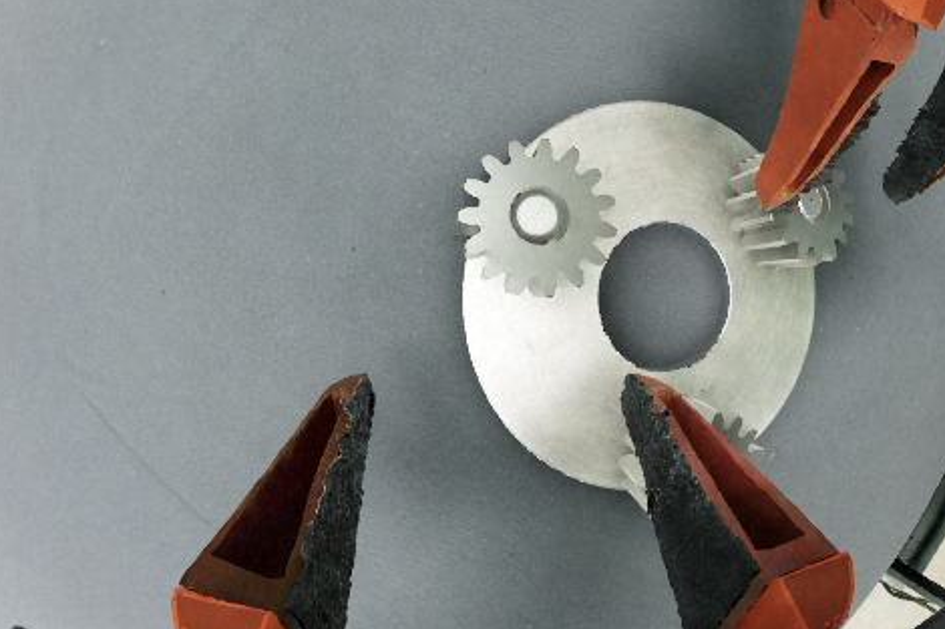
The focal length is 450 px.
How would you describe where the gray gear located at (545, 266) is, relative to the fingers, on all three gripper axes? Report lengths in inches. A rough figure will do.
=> Right 0 inches; up 1 inch; forward 1 inch
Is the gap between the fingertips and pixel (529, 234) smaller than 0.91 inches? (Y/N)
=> N
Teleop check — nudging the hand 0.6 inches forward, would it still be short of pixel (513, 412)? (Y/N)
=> Y
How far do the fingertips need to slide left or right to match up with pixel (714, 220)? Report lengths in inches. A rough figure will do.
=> Right 3 inches
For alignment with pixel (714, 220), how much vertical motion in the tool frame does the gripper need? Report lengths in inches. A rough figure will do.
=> Up 1 inch
